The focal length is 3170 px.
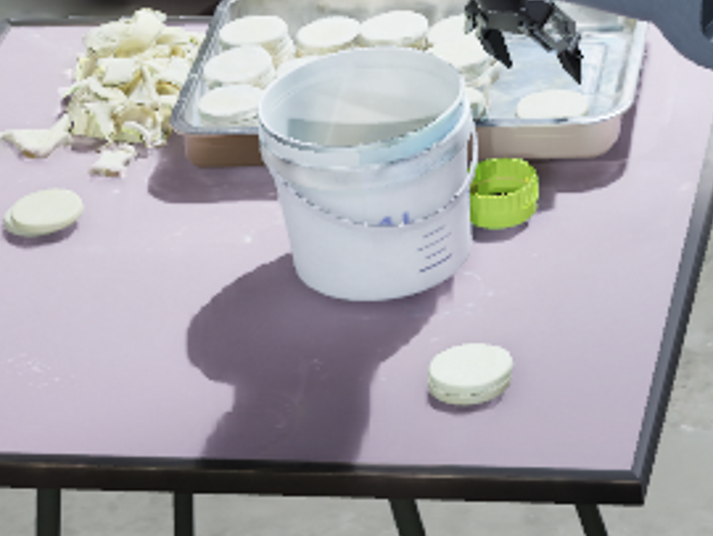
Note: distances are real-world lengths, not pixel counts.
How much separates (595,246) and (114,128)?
589 mm

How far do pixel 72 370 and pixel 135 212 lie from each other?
0.958ft

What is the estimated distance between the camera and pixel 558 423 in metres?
2.808

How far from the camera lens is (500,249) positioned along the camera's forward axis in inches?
121.11

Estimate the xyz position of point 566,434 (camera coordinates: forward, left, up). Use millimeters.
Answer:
(2793, -185, -146)

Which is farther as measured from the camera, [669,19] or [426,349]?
[426,349]

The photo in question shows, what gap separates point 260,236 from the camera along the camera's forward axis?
3.157 meters

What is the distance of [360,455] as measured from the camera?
9.203 ft

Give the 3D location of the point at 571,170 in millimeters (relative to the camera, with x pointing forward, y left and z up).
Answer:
(3190, -216, 98)

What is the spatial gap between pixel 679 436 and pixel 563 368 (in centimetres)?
121.5

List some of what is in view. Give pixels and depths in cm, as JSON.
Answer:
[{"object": "pale dough offcut strip", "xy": [62, 135], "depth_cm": 336.4}, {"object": "white bucket", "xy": [389, 231], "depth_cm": 296.7}, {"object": "pale dough round", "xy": [35, 220], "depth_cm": 320.4}]

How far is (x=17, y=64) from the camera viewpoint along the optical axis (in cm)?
355.5

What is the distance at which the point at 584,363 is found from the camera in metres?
2.887

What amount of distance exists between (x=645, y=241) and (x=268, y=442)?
1.489 feet

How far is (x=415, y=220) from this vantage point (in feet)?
9.781

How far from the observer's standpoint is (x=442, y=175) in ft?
9.772
